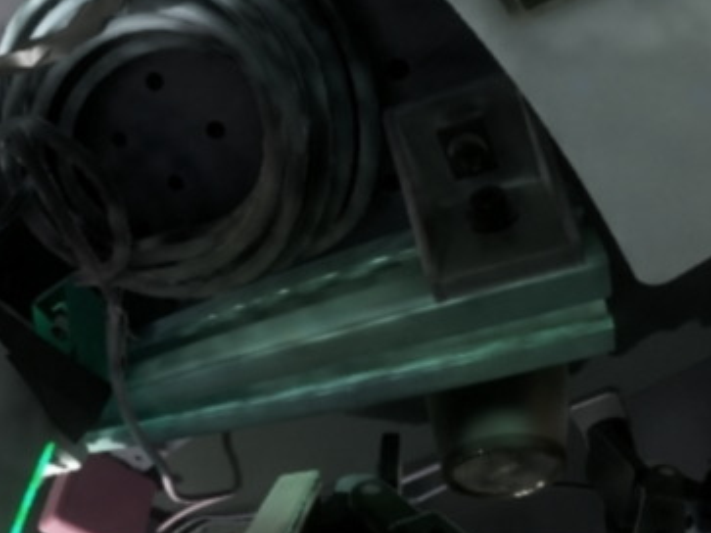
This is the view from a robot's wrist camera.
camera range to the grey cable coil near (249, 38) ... 9.8cm
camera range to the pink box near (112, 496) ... 27.9cm
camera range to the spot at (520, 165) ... 12.2cm
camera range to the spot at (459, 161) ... 11.3cm
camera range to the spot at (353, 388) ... 14.2cm
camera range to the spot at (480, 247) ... 11.1cm
